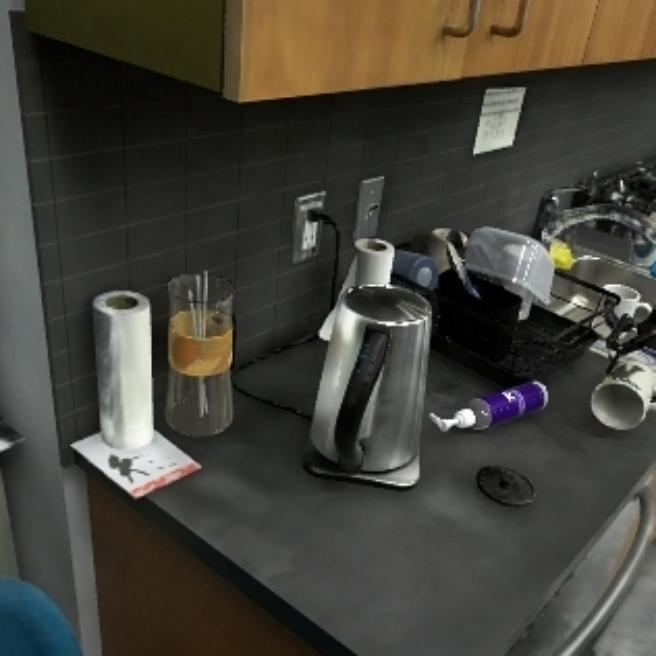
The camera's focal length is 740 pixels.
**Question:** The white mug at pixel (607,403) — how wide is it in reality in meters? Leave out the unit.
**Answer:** 0.110

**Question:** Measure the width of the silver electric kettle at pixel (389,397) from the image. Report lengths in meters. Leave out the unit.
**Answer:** 0.137

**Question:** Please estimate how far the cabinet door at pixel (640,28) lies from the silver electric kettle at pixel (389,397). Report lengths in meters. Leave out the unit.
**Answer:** 0.766

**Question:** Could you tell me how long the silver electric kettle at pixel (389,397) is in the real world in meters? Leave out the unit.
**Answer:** 0.251

